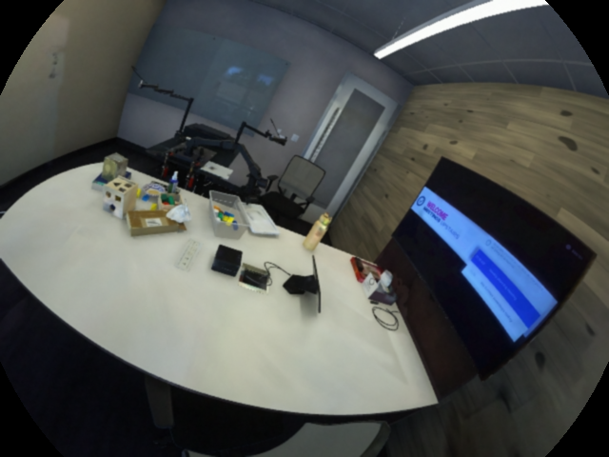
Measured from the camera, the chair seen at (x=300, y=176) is 2888mm away.
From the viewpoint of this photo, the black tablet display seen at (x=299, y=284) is 1108mm away.
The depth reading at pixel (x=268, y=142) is 3156mm.
